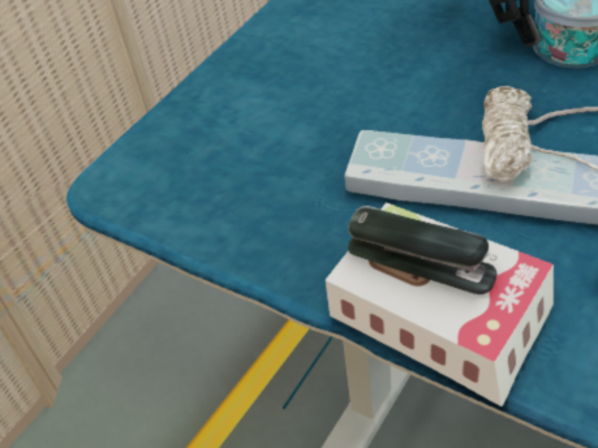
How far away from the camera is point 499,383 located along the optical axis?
0.64 metres

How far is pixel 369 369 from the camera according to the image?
4.649ft

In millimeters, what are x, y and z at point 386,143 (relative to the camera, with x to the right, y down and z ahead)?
(94, -86, 859)

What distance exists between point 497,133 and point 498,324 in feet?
0.78

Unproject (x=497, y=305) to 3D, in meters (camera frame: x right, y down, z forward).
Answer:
(0.163, 0.067, 0.661)

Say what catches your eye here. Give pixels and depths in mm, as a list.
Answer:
- clear round tub [554,38]: 938 mm
- black stapler [398,238]: 666 mm

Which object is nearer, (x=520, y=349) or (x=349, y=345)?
(x=520, y=349)

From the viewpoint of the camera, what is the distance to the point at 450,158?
836mm

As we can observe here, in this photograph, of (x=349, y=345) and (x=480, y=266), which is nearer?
(x=480, y=266)

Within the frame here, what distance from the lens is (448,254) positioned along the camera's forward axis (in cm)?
64.3

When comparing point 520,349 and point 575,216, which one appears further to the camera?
point 575,216

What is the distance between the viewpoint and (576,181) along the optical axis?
2.596 ft

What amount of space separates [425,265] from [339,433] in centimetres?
91.8

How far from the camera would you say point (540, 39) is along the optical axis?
3.128 feet

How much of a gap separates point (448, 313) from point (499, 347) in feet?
0.17

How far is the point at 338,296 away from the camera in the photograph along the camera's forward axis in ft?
2.31

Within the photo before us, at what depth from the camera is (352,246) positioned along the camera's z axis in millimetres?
711

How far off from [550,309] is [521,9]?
397 millimetres
